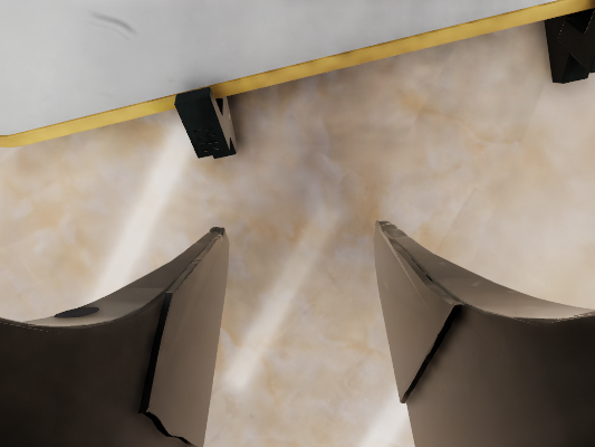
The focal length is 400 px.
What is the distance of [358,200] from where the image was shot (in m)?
0.178

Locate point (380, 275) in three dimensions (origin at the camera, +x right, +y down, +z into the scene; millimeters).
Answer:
(29, 18, 140)

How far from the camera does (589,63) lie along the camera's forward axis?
0.142 meters

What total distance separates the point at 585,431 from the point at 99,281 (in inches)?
7.56

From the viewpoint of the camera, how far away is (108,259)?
187mm

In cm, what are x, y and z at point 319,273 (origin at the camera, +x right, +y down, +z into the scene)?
(1.0, 2.3, 18.2)

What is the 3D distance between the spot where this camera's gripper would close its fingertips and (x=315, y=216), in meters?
0.040

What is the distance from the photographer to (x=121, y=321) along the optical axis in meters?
0.070

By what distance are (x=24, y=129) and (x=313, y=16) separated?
11.8 cm

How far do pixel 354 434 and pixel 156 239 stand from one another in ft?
0.431

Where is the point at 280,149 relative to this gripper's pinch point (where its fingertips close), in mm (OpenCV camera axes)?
(-9, -34, 37)

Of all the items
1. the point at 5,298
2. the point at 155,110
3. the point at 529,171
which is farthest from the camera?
the point at 5,298

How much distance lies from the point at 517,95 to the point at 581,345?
0.155 metres

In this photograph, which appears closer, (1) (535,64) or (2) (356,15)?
(2) (356,15)

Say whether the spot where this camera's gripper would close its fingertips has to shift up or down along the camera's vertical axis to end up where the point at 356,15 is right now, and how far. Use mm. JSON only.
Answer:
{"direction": "up", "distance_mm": 70}

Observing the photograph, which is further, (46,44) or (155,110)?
(155,110)

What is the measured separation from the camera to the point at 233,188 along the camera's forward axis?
18.0 cm

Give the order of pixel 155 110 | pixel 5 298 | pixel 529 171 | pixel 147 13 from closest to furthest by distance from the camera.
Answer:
pixel 147 13
pixel 155 110
pixel 529 171
pixel 5 298

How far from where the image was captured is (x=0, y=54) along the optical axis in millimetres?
129

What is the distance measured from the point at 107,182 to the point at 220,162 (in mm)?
54

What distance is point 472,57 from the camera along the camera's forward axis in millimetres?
169

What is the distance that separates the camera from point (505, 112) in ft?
0.559

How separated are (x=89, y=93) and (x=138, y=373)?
0.112m

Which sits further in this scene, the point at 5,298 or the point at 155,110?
the point at 5,298

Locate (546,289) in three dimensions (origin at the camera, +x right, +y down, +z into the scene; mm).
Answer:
(110, 29, 177)

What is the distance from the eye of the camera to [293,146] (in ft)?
0.580

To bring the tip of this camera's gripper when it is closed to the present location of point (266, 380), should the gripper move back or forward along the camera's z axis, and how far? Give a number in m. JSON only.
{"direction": "forward", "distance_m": 0.049}
